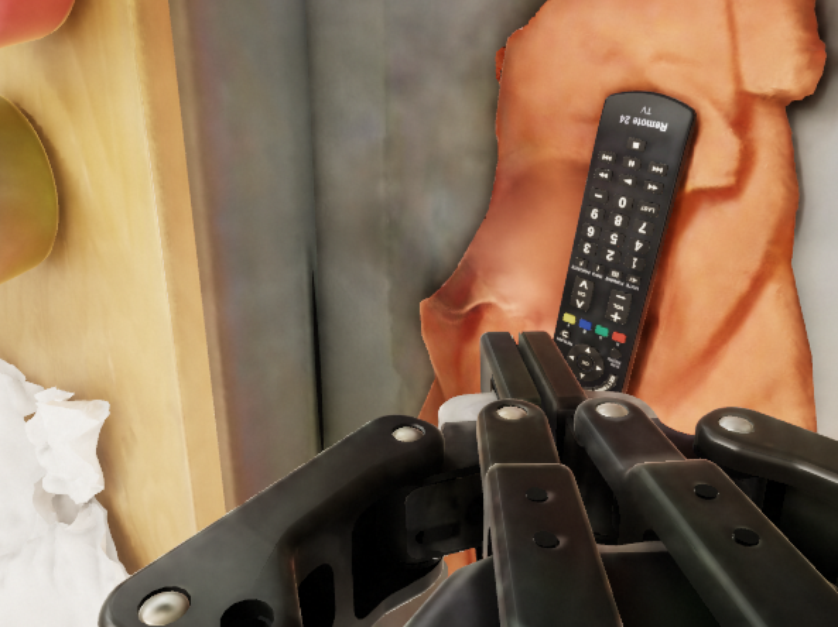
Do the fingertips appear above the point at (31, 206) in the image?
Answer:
no
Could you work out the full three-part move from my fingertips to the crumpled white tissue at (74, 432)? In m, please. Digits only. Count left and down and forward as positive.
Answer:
[+0.205, +0.139, +0.217]
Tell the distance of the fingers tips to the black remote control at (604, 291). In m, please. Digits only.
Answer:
0.275
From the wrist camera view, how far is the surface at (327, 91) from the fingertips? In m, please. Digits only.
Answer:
0.427
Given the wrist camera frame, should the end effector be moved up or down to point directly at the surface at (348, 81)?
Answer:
up
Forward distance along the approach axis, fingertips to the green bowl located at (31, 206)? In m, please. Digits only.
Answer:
0.226
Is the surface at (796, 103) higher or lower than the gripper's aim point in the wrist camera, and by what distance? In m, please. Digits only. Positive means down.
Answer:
-0.044
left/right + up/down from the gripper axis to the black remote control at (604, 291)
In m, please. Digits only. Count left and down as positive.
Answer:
[-0.102, +0.065]
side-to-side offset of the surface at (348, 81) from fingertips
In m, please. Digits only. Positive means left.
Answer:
+0.051
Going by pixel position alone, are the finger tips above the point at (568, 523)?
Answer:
yes
